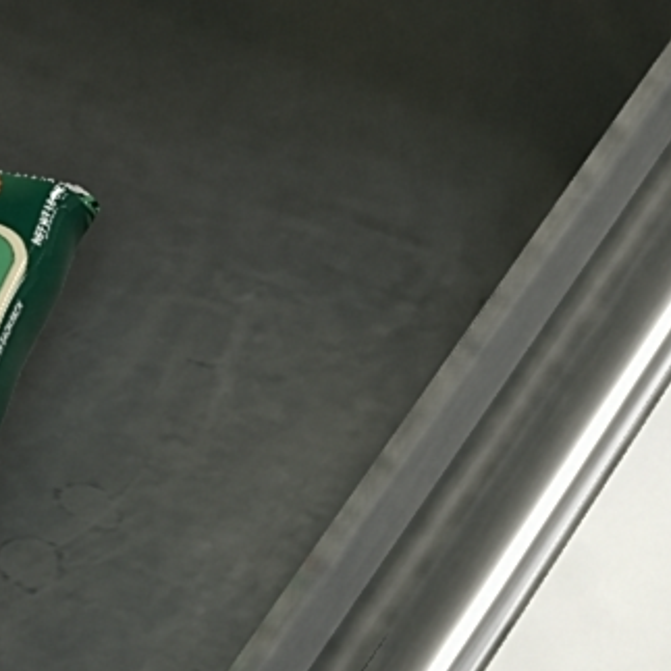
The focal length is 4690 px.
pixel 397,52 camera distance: 113.1 cm.
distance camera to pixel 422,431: 93.0 cm.
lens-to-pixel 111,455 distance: 109.0 cm.
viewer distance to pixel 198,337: 112.1 cm.
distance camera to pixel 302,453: 109.4 cm.
